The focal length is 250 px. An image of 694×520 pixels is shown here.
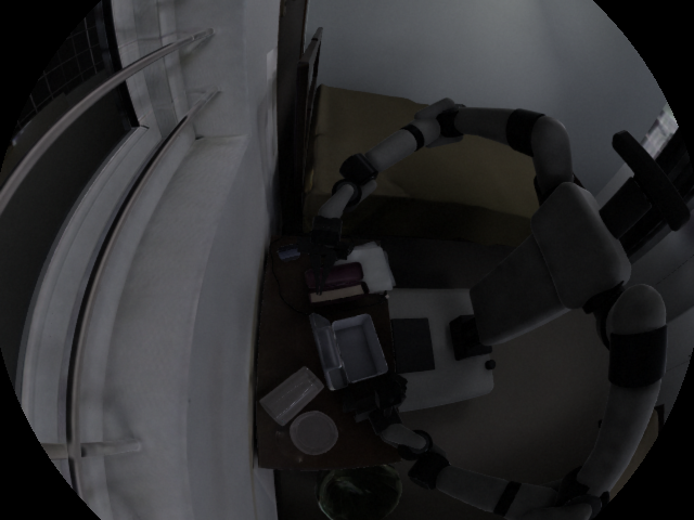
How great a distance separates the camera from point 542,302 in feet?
1.164

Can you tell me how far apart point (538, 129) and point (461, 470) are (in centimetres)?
57.8

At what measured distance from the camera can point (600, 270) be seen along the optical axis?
0.217m

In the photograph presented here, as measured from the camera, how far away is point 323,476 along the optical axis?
50.0 centimetres

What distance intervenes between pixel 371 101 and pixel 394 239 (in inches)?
29.93

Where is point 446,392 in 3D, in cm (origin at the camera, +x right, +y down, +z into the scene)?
(35.2, 47.2, 73.9)

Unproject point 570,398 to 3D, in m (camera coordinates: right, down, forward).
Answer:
(1.405, 0.868, 0.909)

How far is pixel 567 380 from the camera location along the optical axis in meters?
0.972

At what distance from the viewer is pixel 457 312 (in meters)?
0.914

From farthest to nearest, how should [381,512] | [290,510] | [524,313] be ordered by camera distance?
[290,510]
[381,512]
[524,313]

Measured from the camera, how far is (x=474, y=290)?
58.1 centimetres

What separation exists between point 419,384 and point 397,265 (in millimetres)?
615

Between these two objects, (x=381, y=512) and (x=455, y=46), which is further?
(x=455, y=46)

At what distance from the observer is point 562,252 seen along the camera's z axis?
29.3 centimetres

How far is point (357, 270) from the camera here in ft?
2.069

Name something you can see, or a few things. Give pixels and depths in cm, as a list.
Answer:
- clear round dish (306, 436): 42.0 cm
- purple glasses case (337, 271): 62.9 cm
- clear cylindrical cup (279, 403): 39.9 cm
- plastic box (352, 337): 55.9 cm

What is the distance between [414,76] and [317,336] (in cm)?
167.3
